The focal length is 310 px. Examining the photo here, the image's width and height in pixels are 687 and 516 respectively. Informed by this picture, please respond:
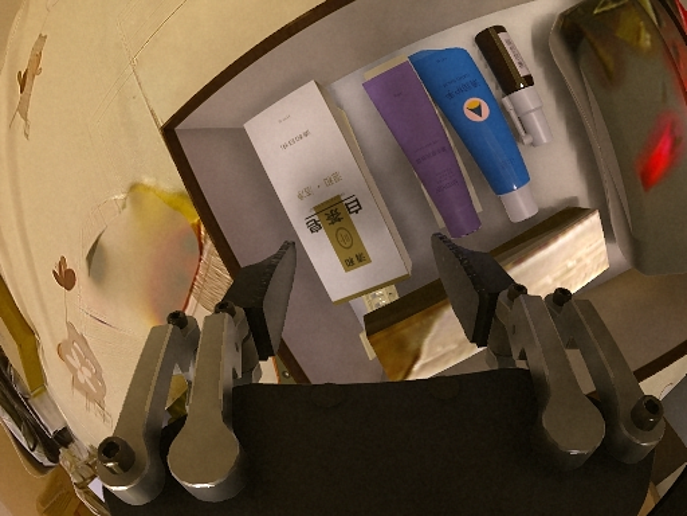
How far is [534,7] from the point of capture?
151 mm

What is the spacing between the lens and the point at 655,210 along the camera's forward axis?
0.11 m

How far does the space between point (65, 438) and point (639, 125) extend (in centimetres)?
159.3

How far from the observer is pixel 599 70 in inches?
4.17

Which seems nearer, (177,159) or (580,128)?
(177,159)

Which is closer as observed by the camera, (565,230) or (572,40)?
(572,40)

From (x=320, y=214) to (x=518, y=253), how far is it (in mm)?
130

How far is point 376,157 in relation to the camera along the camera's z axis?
0.22 metres

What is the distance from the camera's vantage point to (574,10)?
0.10 m

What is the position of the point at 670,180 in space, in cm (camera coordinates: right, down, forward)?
(18.2, -4.3, 9.9)

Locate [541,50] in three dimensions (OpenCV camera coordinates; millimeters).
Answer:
(149, -157, 164)

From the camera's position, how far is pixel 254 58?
120 mm

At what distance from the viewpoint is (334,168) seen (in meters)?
0.18

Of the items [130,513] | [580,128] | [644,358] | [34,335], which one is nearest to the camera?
[130,513]

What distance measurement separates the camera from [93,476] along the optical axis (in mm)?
582

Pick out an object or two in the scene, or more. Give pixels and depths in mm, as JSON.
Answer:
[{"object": "blue hand cream tube", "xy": [490, 132], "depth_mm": 179}, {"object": "purple cream tube", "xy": [428, 137], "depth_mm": 177}, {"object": "brown spray bottle", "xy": [506, 67], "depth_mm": 160}]

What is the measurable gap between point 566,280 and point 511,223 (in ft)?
0.21

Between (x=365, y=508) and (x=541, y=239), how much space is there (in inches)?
7.76
